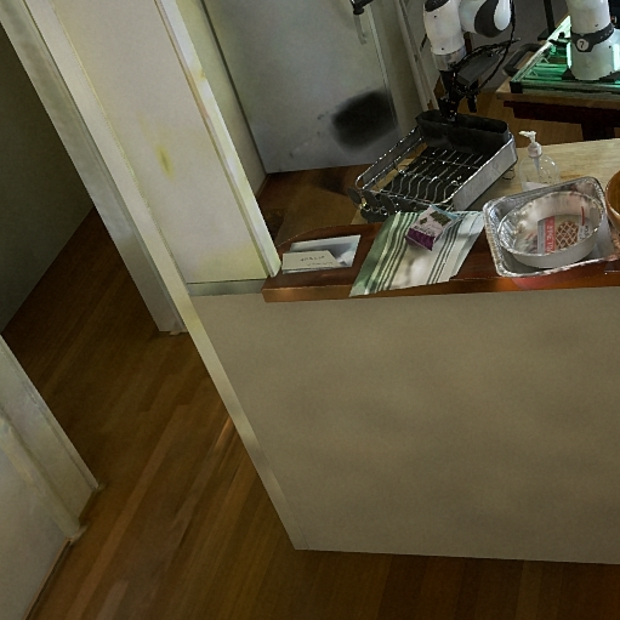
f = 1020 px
Input: Let me check the distance from the dish rack located at [504, 159] to the dark grey utensil holder located at [475, 132]. Use a full sentence.
Output: Going straight from the dish rack located at [504, 159] to the dark grey utensil holder located at [475, 132] covers 12 centimetres.
Input: Depth to point [374, 496], please. Tell me briefly.
Output: Measured from the camera, point [374, 496] is 289 centimetres away.
Input: In this picture, how far from the camera is the dish rack located at [504, 159]? Use a full sentence.
Output: The distance from the camera to the dish rack located at [504, 159] is 267 centimetres.
Input: how far away is point [419, 359] from the camera in this shot
Tell me briefly.
Output: Point [419, 359] has a depth from the camera of 248 centimetres.
Input: the depth at the booklet located at [343, 248]? Use a full sentence.
Output: The scene depth at the booklet located at [343, 248] is 245 centimetres.
Input: I wonder if point [478, 538] is further away from the camera than point [350, 318]. (yes/no)
Output: yes
Input: Straight-line distance, the booklet located at [343, 248] to point [515, 527]? Use a full sentence.
Output: The vector from the booklet located at [343, 248] to point [515, 527] has a length of 97 centimetres.
Input: What's the depth to point [515, 527]? Tell me briefly.
Output: The camera sees point [515, 527] at a depth of 281 centimetres.
